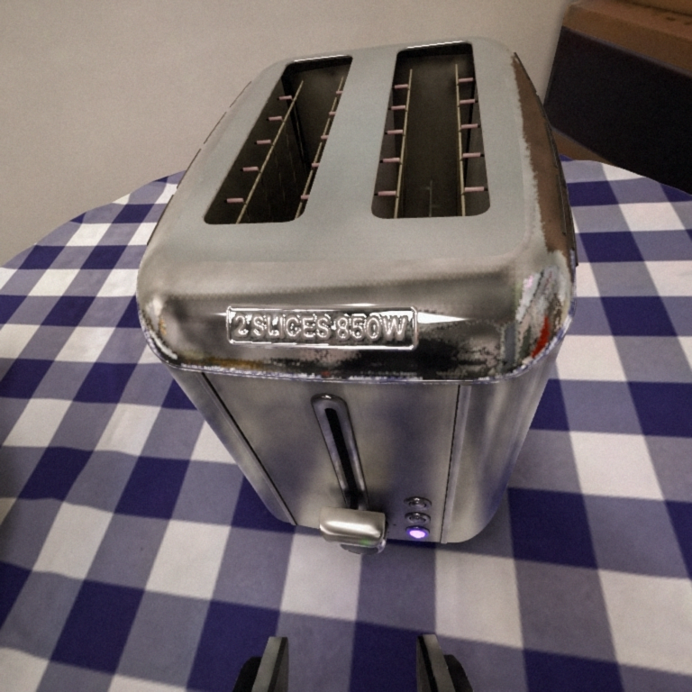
deeper object, the surface at (300, 537) vs the silver toaster @ (367, 295): The surface at (300, 537)
deeper object, the surface at (411, 596) vs the surface at (129, 445): The surface at (129, 445)
deeper object, the surface at (198, 146) vs the surface at (340, 592): The surface at (198, 146)
the surface at (501, 517) depth (from camera): 23.7 cm
the surface at (401, 616) / the silver toaster @ (367, 295) distance: 19.5 cm
